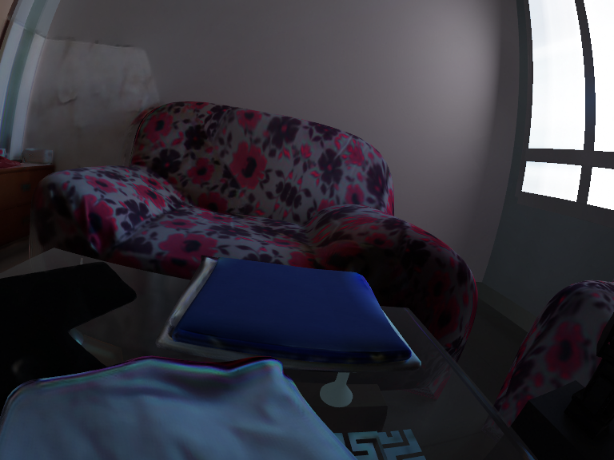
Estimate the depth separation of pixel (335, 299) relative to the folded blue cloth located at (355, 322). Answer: 2.1 in
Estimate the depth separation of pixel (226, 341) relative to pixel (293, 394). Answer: 1.8 in
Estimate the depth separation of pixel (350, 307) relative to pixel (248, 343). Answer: 4.2 in
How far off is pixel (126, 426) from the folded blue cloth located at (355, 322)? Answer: 10.1 in
